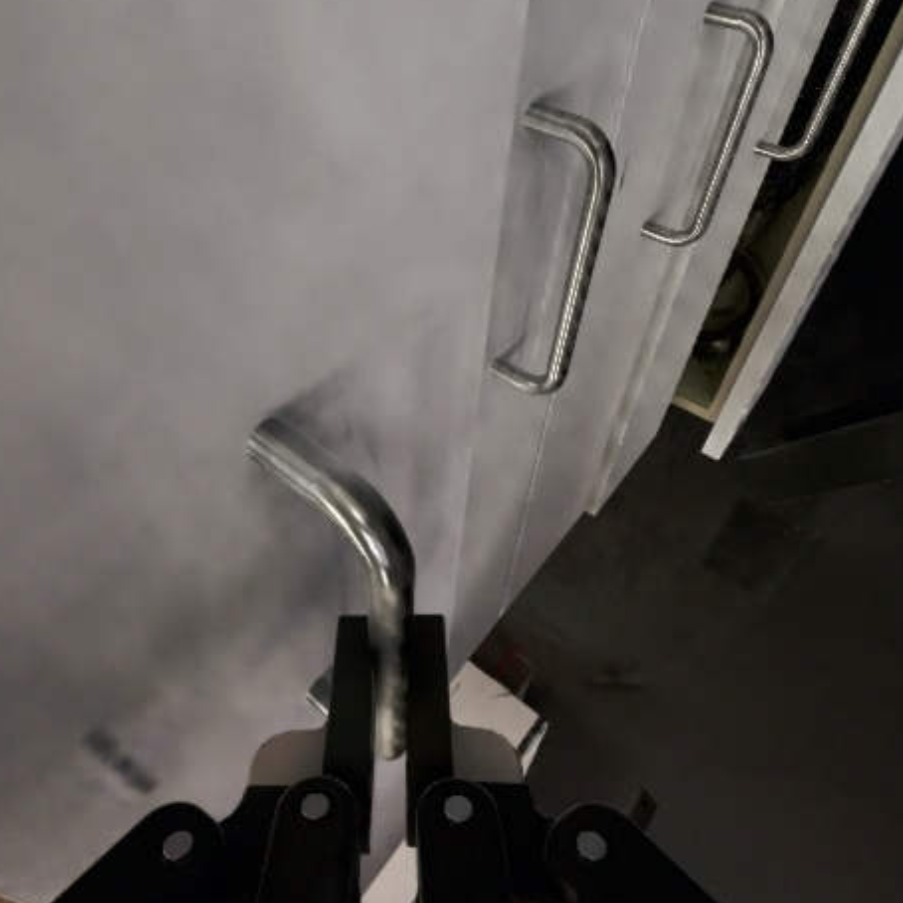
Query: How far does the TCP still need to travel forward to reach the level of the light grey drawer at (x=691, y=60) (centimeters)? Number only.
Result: 22.3
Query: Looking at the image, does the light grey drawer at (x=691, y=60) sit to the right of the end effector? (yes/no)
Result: yes
